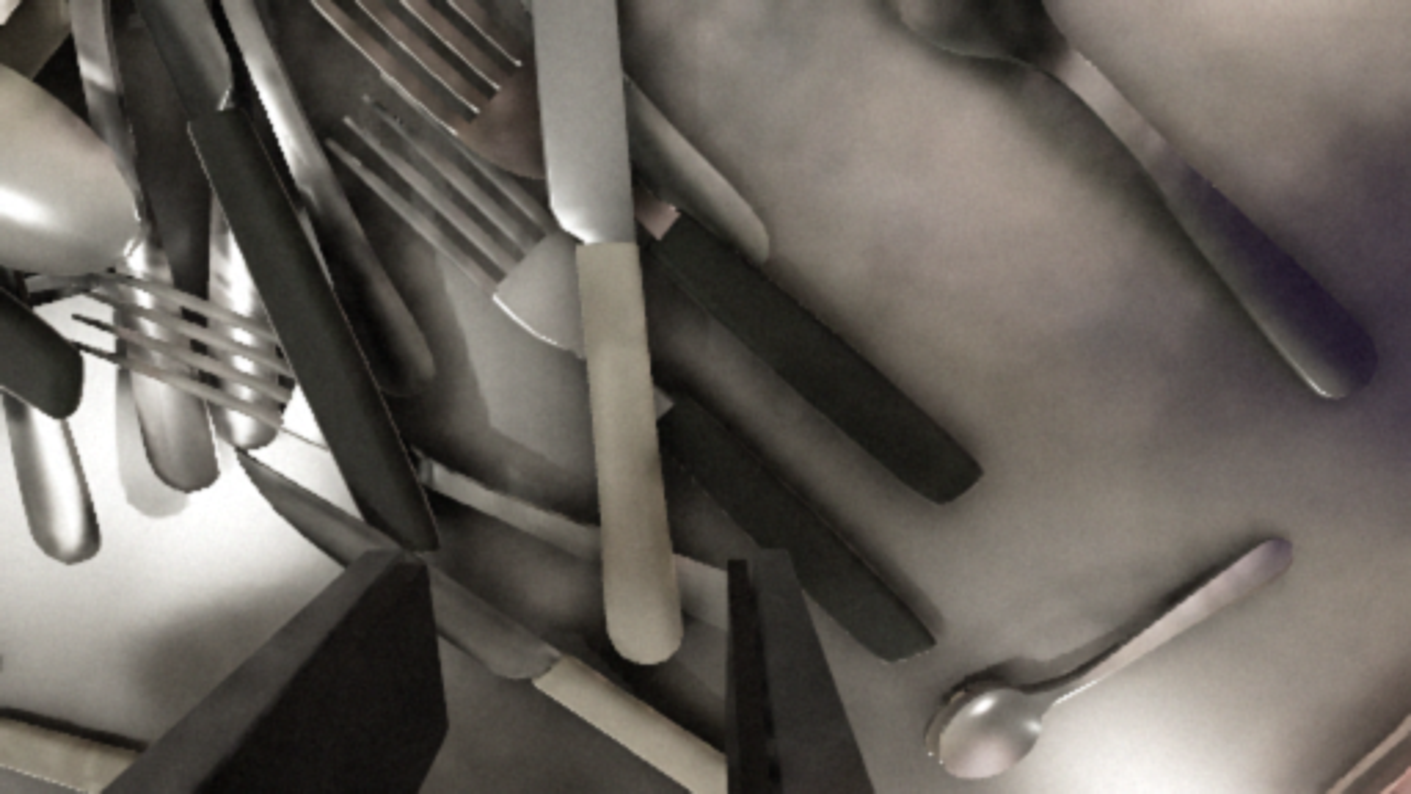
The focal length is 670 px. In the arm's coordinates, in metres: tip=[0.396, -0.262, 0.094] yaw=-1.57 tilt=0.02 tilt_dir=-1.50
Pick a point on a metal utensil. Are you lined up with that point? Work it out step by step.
Metal utensil: pixel (1023, 31)
Where the gripper would land: (635, 429)
Error right in the picture ≈ 0.080 m
Error up in the picture ≈ 0.082 m
Picture right, in the arm's axes = (cos(yaw), sin(yaw)) = (cos(-1.57), sin(-1.57)) = (0.001, -1.000)
Picture up, in the arm's axes = (-sin(yaw), cos(yaw)) = (1.000, 0.001)
Move = error right * picture right + error up * picture up = 0.080 * (0.001, -1.000) + 0.082 * (1.000, 0.001) = (0.082, -0.080) m
Goal = tip + move = (0.396, -0.262) + (0.082, -0.080) = (0.478, -0.342) m
Distance to move = sqrt(0.082^2 + (-0.080)^2) = 0.115 m
Lined up (within 0.02 m)? 0.115 >= 0.02, so no
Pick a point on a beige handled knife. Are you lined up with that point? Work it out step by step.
Beige handled knife: pixel (637, 624)
Where the gripper would land: (635, 429)
Error right in the picture ≈ -0.001 m
Error up in the picture ≈ -0.052 m
Picture right, in the arm's axes = (cos(yaw), sin(yaw)) = (cos(-1.57), sin(-1.57)) = (0.001, -1.000)
Picture up, in the arm's axes = (-sin(yaw), cos(yaw)) = (1.000, 0.001)
Move = error right * picture right + error up * picture up = -0.001 * (0.001, -1.000) + (-0.052) * (1.000, 0.001) = (-0.052, 0.001) m
Goal = tip + move = (0.396, -0.262) + (-0.052, 0.001) = (0.344, -0.261) m
Distance to move = sqrt((-0.052)^2 + 0.001^2) = 0.052 m
Lined up (within 0.02 m)? 0.052 >= 0.02, so no
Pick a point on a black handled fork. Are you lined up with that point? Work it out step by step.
Black handled fork: pixel (750, 511)
Where the gripper would land: (635, 429)
Error right in the picture ≈ 0.027 m
Error up in the picture ≈ -0.024 m
Picture right, in the arm's axes = (cos(yaw), sin(yaw)) = (cos(-1.57), sin(-1.57)) = (0.001, -1.000)
Picture up, in the arm's axes = (-sin(yaw), cos(yaw)) = (1.000, 0.001)
Move = error right * picture right + error up * picture up = 0.027 * (0.001, -1.000) + (-0.024) * (1.000, 0.001) = (-0.024, -0.027) m
Goal = tip + move = (0.396, -0.262) + (-0.024, -0.027) = (0.372, -0.289) m
Distance to move = sqrt((-0.024)^2 + (-0.027)^2) = 0.036 m
Lined up (within 0.02 m)? 0.036 >= 0.02, so no
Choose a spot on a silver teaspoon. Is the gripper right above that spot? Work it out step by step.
Silver teaspoon: pixel (982, 737)
Where the gripper would land: (635, 429)
Error right in the picture ≈ 0.091 m
Error up in the picture ≈ -0.091 m
Picture right, in the arm's axes = (cos(yaw), sin(yaw)) = (cos(-1.57), sin(-1.57)) = (0.001, -1.000)
Picture up, in the arm's axes = (-sin(yaw), cos(yaw)) = (1.000, 0.001)
Move = error right * picture right + error up * picture up = 0.091 * (0.001, -1.000) + (-0.091) * (1.000, 0.001) = (-0.091, -0.091) m
Goal = tip + move = (0.396, -0.262) + (-0.091, -0.091) = (0.305, -0.353) m
Distance to move = sqrt((-0.091)^2 + (-0.091)^2) = 0.129 m
Lined up (within 0.02 m)? 0.129 >= 0.02, so no
